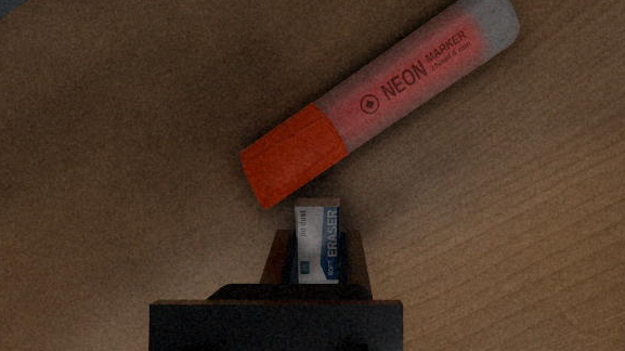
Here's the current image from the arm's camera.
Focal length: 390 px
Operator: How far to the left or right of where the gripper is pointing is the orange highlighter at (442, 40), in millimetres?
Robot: right by 45
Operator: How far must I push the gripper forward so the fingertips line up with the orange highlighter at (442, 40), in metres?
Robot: 0.010
